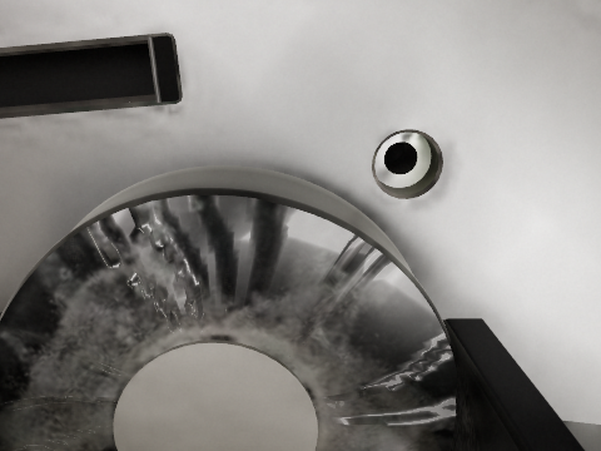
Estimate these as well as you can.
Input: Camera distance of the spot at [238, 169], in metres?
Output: 0.089 m.
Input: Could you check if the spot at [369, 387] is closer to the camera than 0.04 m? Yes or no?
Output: No.
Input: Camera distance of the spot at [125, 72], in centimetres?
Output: 12.1 cm.
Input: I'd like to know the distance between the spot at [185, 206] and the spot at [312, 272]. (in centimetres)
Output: 1.9 cm.
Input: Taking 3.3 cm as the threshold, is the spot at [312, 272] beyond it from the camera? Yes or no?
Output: Yes.
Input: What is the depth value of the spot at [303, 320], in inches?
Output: 3.2 in.
